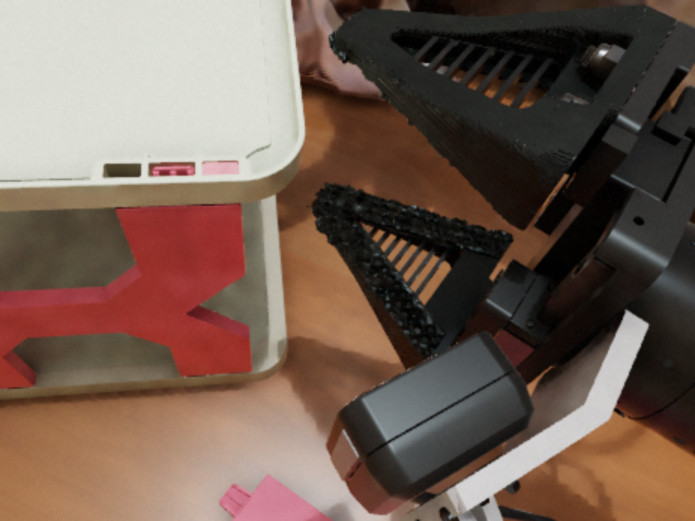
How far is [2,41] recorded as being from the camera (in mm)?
210

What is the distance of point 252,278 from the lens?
0.365 meters

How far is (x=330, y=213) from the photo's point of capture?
0.229 metres

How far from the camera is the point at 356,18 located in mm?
163

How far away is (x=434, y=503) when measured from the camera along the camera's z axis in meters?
0.123

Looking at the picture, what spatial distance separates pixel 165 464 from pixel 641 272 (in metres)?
0.273

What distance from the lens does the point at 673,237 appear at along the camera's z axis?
12.6cm

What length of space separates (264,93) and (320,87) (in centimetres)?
27.9

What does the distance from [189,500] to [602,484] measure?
0.238 m

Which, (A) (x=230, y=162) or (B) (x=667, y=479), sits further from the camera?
(B) (x=667, y=479)

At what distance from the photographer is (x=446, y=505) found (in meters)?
0.116

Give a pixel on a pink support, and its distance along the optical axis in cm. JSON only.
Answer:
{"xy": [147, 308], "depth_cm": 24.7}

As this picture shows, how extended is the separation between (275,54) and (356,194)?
0.205 ft

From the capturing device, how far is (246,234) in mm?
381

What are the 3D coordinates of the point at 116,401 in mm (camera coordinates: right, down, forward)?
(-136, 83, 326)

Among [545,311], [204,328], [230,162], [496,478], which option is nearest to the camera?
[496,478]

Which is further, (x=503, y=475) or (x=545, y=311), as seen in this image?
(x=545, y=311)

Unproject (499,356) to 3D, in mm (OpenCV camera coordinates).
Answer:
(34, 22, 128)
